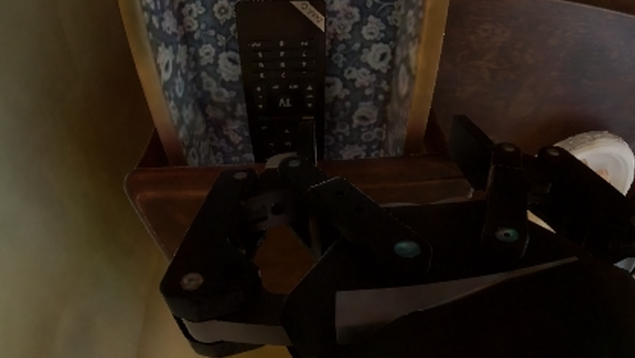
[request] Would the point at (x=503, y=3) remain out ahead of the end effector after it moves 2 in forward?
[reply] Yes.
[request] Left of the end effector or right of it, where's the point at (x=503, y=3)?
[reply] Right.
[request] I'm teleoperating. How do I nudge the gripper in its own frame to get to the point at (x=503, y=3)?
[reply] Right 5.0 in; up 2.5 in; forward 4.6 in.
